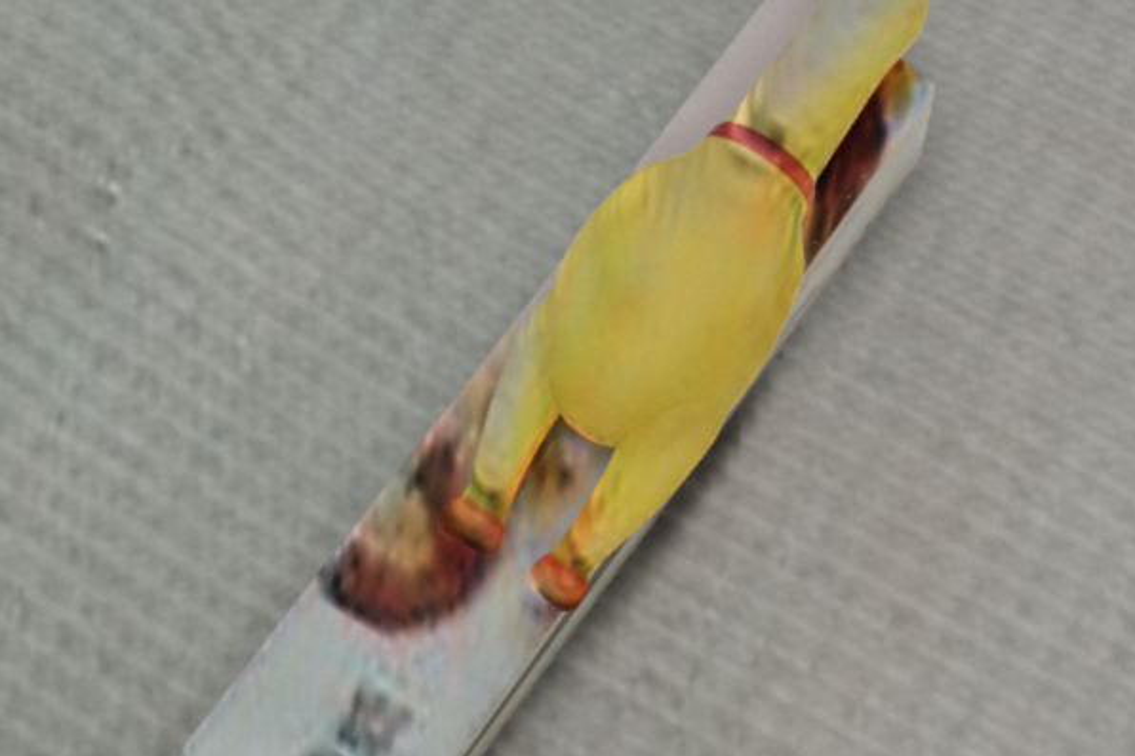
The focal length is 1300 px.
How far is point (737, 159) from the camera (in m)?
0.25
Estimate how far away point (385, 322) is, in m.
0.31
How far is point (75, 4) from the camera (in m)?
0.33
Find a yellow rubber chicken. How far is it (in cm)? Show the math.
Location: (648, 256)
Edge pixels: (596, 209), (782, 330)
Apparent size = sqrt((782 - 596)**2 + (330 - 209)**2) = 222 px
Physical size ~ 4.3 cm
Distance from the camera = focal length * physical size / apparent size = 1300 * 4.3 / 222 = 25.2 cm
